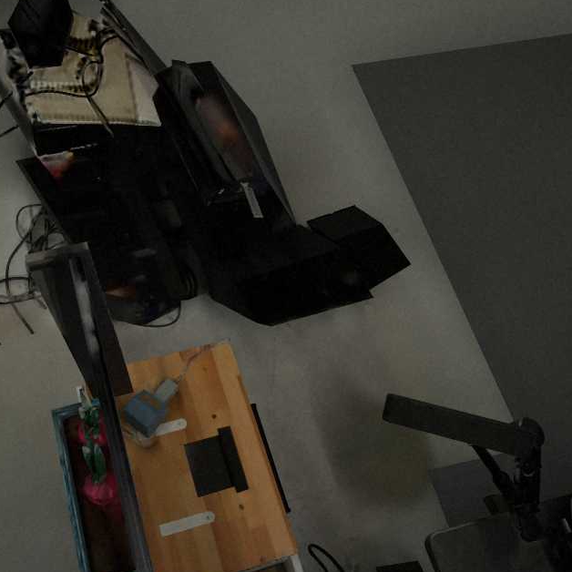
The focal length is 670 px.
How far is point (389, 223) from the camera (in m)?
2.115
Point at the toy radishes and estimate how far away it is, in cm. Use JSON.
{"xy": [107, 485], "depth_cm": 97.5}
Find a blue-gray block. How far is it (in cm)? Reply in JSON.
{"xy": [148, 407], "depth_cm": 113.9}
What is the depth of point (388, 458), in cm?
174.5
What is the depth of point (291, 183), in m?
2.185
